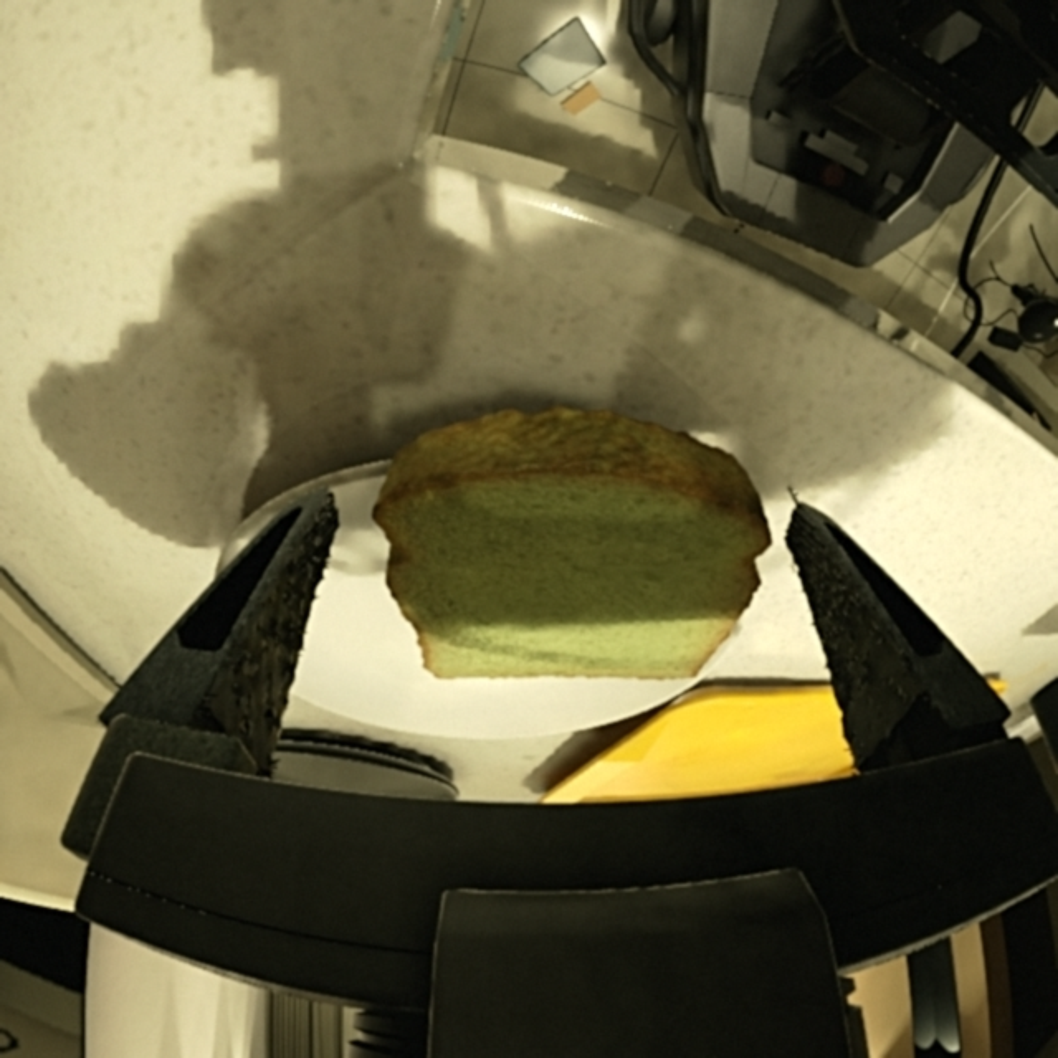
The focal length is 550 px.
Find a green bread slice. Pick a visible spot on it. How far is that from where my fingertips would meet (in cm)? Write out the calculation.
Where the fingertips would meet: at (569, 527), depth ≈ 11.8 cm
Green bread slice: at (524, 574), depth ≈ 13.6 cm
Forward = object depth - fingertip depth = 13.6 - 11.8 = 1.8 cm
Right of the fingertips ≈ -1.0 cm
Down from the fingertips ≈ 1.2 cm
Distance = √(forward² + right² + down²) = √(1.8² + (-1.0)² + 1.2²) = 2.4 cm
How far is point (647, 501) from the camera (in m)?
0.105
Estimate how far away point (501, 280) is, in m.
0.112
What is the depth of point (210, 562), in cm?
18.8
